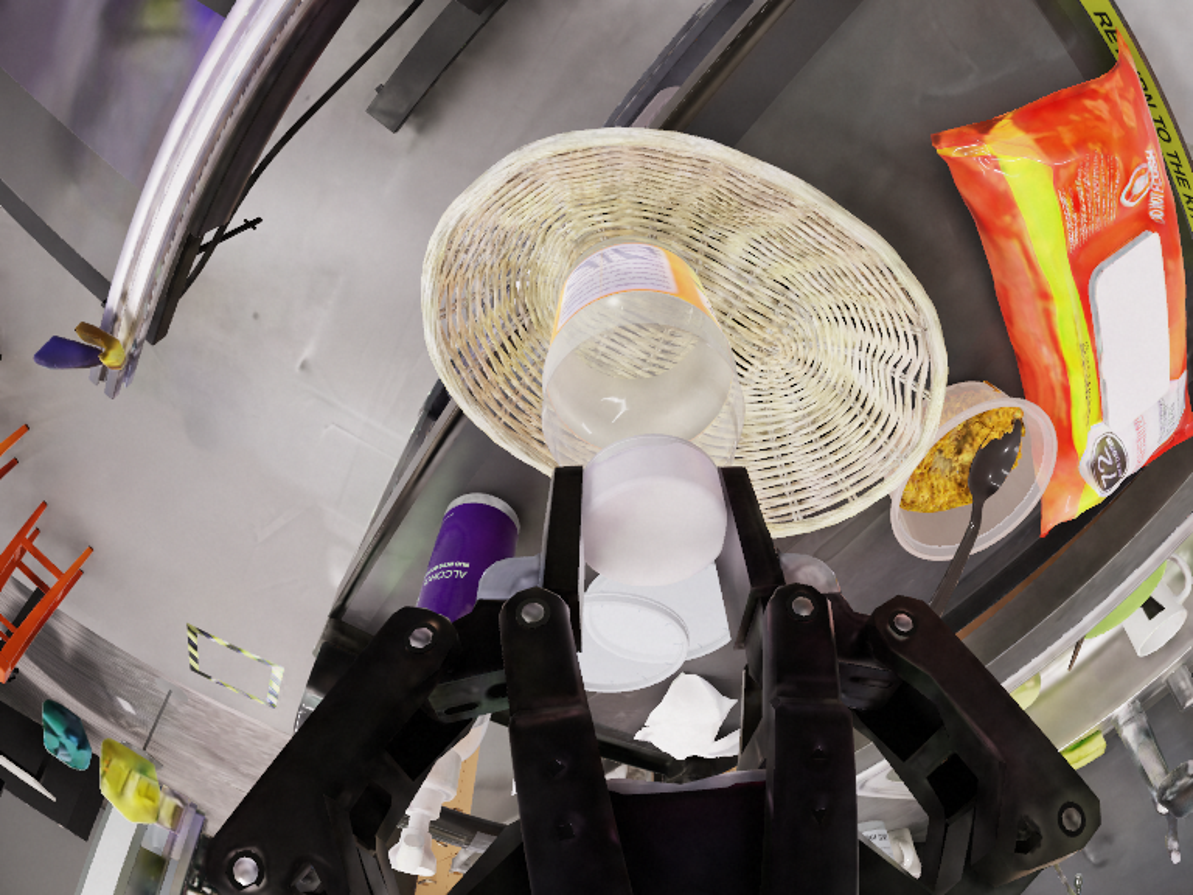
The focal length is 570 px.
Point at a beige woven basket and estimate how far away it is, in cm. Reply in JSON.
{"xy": [670, 156], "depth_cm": 18.2}
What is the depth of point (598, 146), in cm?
18.4
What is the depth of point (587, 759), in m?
0.07
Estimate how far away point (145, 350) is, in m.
1.17
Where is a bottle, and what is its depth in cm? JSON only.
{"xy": [608, 356], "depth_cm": 14.3}
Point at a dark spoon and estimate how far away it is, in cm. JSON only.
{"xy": [998, 468], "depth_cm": 30.1}
